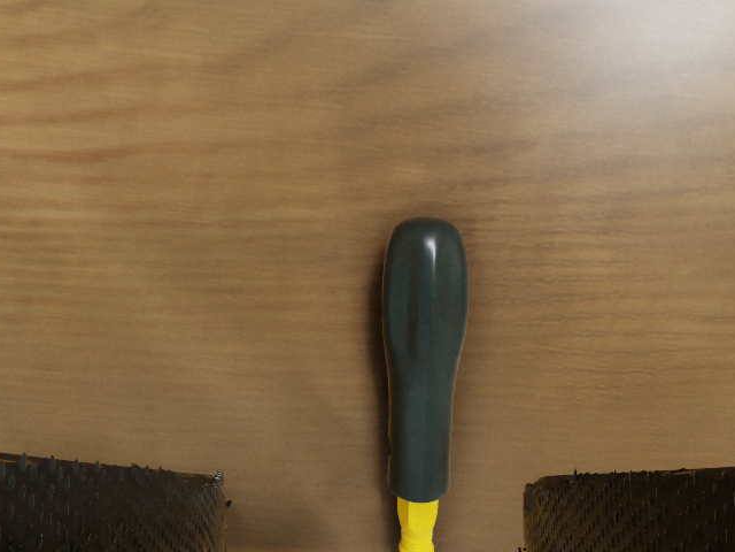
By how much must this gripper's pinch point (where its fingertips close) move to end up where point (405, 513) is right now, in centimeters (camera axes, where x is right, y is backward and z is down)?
(1.0, -5.2, 2.5)

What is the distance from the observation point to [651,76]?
12.0 cm

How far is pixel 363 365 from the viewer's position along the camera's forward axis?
139mm

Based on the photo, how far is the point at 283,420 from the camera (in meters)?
0.14

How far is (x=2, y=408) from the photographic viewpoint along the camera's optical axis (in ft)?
0.48

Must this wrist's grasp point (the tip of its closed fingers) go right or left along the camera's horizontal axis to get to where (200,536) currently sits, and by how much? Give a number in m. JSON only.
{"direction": "left", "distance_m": 0.025}

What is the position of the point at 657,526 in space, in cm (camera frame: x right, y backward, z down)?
(2.7, -4.4, 2.3)

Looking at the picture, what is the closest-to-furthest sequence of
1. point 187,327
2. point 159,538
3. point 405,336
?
point 159,538
point 405,336
point 187,327

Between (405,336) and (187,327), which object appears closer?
(405,336)

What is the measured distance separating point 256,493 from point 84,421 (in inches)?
2.21

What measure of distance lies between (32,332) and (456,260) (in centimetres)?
12.2

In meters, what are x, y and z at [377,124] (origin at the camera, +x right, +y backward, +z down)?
(0.003, -0.125, -0.039)

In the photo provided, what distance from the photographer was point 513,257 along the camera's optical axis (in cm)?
13.1

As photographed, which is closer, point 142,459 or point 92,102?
point 92,102

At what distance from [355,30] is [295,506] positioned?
137 millimetres

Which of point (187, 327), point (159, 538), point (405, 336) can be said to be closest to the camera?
point (159, 538)

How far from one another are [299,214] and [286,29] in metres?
0.05

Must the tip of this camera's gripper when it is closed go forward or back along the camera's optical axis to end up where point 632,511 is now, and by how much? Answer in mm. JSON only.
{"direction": "back", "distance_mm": 34}

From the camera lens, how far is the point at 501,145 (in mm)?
125

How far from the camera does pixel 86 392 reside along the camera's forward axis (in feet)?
0.47

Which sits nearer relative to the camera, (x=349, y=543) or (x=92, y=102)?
(x=92, y=102)

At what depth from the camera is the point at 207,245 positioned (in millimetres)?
133

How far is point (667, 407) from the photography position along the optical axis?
13.9cm

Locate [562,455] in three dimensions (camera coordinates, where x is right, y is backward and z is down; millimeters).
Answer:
(58, -143, 54)

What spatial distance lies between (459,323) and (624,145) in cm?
6.4

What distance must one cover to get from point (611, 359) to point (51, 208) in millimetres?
162

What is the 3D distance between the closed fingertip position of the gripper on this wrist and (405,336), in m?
0.04
